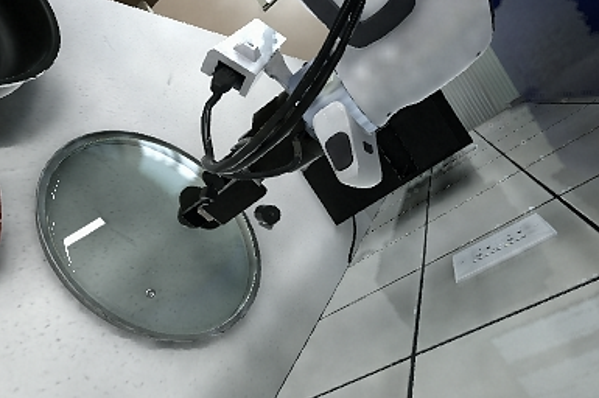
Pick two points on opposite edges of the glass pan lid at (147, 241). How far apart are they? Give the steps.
Physical span ≈ 26.3 cm
Edges: (61, 146), (227, 329)
Span in pixels = √((227 - 61)² + (329 - 146)²) = 247 px
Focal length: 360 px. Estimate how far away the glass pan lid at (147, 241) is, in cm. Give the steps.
Depth = focal length · physical span / span in pixels = 360 · 26.3 / 247 = 38.3 cm
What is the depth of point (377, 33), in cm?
27.5
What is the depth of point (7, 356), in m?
0.26
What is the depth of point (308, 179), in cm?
84.8
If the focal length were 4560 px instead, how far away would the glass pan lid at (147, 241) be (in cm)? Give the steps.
Depth = focal length · physical span / span in pixels = 4560 · 26.3 / 247 = 485.5 cm
